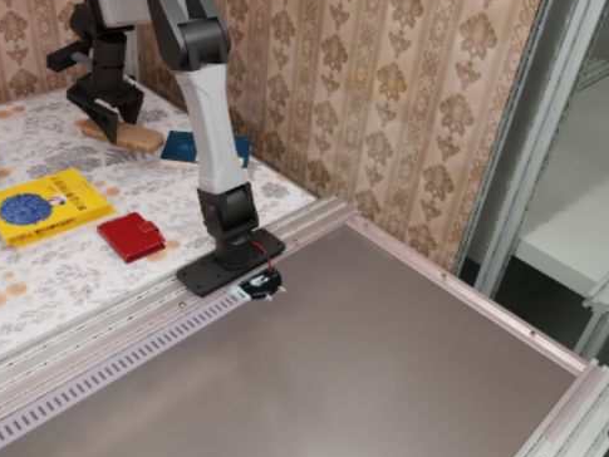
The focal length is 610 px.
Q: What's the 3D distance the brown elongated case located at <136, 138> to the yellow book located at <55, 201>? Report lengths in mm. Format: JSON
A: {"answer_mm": 192}
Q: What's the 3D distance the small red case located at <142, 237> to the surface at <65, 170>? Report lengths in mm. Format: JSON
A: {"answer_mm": 292}
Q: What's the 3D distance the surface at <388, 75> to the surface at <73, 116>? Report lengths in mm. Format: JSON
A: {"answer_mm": 768}
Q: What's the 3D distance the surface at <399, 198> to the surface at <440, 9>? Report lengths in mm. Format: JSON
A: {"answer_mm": 361}
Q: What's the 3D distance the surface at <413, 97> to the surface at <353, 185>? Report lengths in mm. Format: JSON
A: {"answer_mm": 254}
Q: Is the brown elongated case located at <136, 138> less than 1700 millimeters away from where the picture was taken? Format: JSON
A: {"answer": true}
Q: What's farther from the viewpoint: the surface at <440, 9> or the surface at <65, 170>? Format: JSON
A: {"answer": "surface at <65, 170>"}
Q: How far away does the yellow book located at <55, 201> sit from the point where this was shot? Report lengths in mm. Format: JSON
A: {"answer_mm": 1134}
